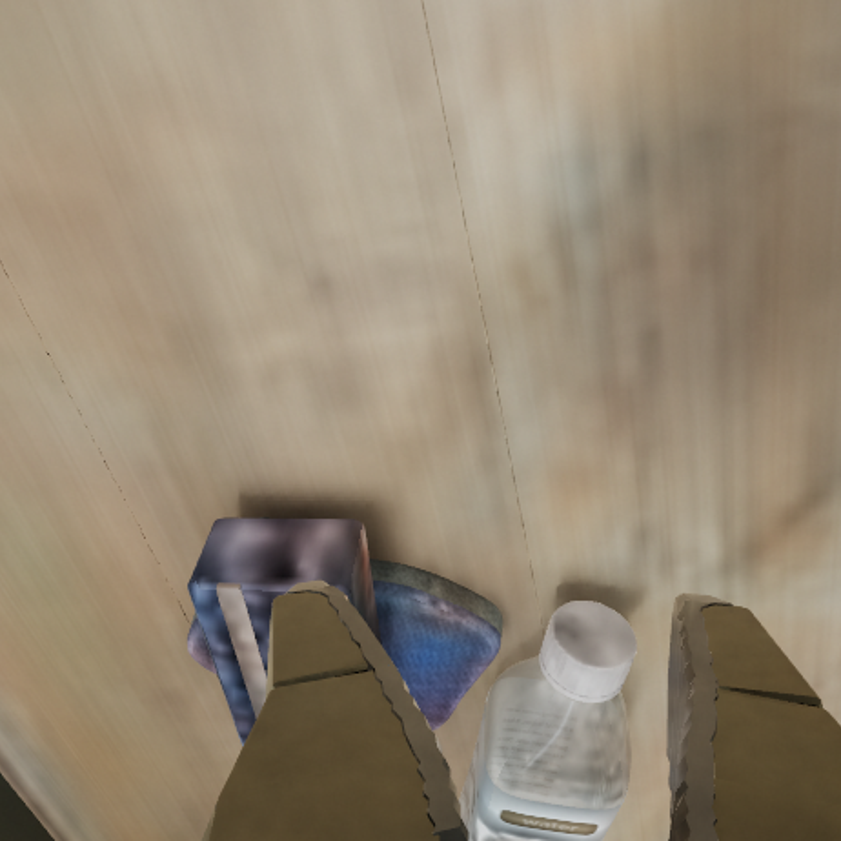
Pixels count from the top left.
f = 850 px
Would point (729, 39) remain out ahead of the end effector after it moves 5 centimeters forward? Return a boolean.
True
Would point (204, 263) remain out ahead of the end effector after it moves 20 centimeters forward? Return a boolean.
False
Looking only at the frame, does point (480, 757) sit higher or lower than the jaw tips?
Lower
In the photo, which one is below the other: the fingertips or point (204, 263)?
The fingertips
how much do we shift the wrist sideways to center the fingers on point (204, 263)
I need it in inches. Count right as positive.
-3.5
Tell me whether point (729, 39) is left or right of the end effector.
right
